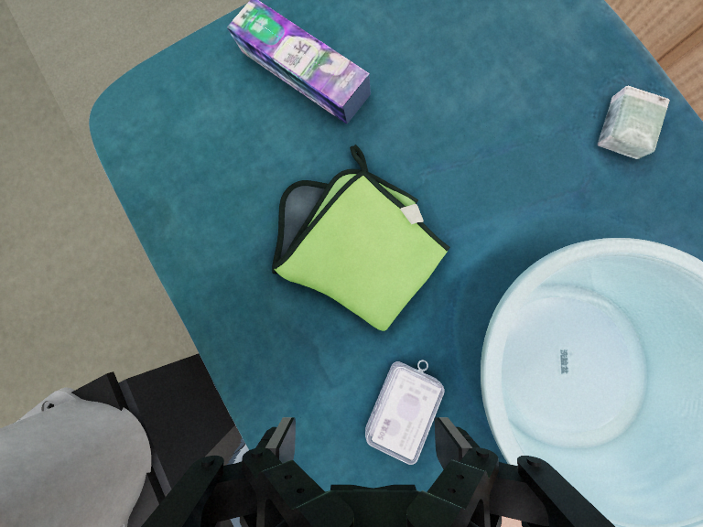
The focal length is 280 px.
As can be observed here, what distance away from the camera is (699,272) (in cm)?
25.4

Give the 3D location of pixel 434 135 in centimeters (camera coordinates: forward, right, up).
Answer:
(37.0, 10.8, 16.6)

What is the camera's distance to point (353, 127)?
1.227 ft

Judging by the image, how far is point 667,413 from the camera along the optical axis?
0.300 m

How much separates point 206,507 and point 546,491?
0.124 m

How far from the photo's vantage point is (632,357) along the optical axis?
329 millimetres

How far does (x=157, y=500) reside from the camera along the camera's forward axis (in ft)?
1.038

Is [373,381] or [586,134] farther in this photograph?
[586,134]

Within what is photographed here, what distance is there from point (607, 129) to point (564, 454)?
0.386m

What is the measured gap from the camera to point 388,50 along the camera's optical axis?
1.267 ft

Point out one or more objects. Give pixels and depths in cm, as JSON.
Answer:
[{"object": "small case", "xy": [398, 406], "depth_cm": 30.7}, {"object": "purple toothpaste box", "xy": [328, 80], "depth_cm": 33.6}, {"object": "green towel", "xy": [367, 221], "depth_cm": 33.7}]

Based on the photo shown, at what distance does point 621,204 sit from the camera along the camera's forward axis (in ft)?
1.163

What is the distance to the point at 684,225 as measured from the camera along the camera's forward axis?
0.350 m

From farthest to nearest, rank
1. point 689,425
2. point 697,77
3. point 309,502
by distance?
point 697,77
point 689,425
point 309,502

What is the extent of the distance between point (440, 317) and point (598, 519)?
0.848ft

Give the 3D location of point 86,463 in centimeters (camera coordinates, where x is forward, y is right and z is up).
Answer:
(27.2, -25.4, -19.1)

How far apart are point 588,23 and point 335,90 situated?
364 millimetres

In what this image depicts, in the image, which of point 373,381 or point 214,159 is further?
point 214,159
